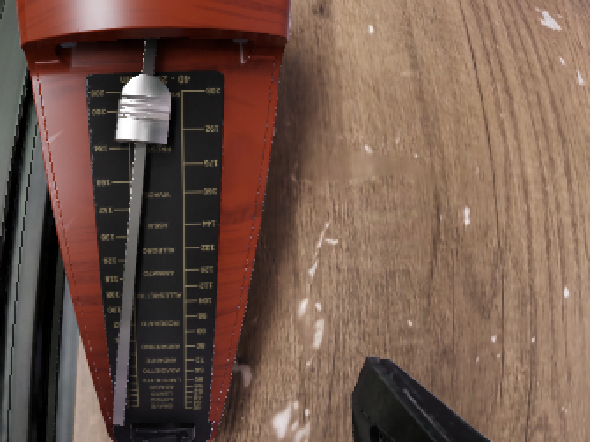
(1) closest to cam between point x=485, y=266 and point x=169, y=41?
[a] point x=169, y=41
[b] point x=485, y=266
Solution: [a]
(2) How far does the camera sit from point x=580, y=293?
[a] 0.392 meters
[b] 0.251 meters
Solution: [b]
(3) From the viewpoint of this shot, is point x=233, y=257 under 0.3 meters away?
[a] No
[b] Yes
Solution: [b]
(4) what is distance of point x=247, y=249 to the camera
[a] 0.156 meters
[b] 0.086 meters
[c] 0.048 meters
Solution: [a]
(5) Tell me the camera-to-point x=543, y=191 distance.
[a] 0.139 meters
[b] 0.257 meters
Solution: [b]
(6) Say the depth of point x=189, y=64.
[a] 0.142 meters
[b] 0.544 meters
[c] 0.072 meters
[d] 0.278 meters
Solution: [a]
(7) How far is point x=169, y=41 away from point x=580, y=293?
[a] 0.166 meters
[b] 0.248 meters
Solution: [b]
